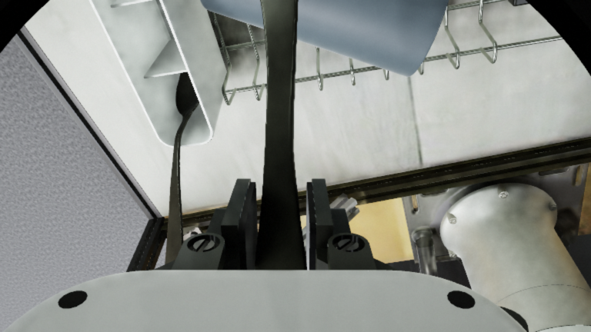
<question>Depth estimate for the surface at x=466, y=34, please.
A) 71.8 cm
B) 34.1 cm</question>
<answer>B)</answer>
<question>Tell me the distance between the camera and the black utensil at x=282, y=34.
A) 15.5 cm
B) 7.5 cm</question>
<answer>A)</answer>
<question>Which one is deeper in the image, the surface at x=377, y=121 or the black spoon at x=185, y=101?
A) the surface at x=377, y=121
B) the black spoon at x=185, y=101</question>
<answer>A)</answer>
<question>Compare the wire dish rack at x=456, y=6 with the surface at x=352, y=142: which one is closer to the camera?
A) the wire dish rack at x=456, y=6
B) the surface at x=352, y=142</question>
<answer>A)</answer>
